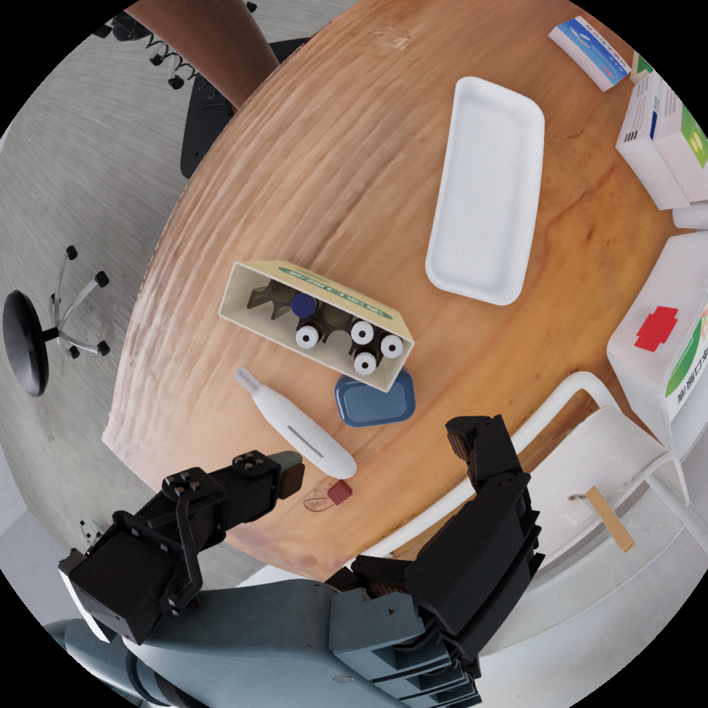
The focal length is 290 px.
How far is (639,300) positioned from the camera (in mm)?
187

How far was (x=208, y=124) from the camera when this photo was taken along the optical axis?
0.555 meters

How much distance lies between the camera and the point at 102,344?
1.057 metres

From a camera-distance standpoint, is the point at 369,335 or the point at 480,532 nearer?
the point at 480,532

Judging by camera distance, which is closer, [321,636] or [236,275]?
[321,636]

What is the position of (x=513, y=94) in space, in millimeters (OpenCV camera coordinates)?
(127, -208, 134)

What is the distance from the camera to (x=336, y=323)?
0.166 meters

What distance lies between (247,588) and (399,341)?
125 mm

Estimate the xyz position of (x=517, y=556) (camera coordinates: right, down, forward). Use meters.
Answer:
(0.055, 0.068, 0.068)

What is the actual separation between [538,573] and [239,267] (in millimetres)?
564

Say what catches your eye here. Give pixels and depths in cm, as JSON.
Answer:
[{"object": "chair", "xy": [34, 355], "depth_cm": 65.4}, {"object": "small white tray", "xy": [473, 258], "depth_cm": 20.2}, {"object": "white thermometer", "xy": [321, 446], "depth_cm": 24.8}]

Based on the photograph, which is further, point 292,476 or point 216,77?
point 216,77

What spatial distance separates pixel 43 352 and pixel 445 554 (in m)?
1.500

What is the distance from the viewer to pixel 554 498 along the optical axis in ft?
0.567

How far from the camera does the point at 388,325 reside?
0.145 m

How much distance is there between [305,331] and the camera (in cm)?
14.2

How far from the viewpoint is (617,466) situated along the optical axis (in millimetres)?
136

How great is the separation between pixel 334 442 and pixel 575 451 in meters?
0.219
